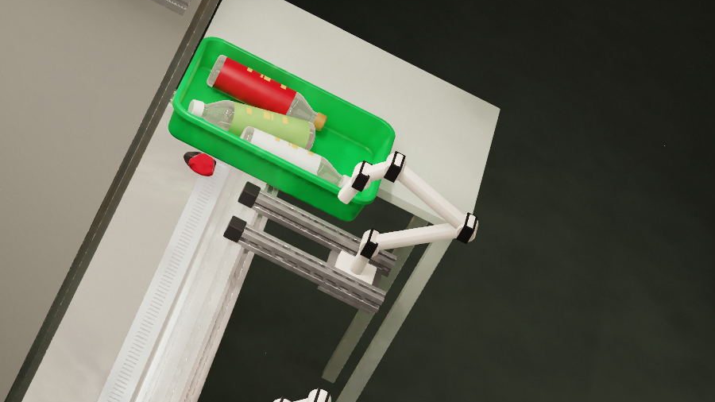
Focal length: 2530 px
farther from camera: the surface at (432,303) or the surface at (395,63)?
the surface at (432,303)
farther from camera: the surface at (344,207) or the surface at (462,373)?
the surface at (462,373)
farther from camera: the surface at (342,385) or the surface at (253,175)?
the surface at (342,385)
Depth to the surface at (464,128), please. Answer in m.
about 4.94 m
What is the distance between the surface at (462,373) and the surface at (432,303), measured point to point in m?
about 0.23 m
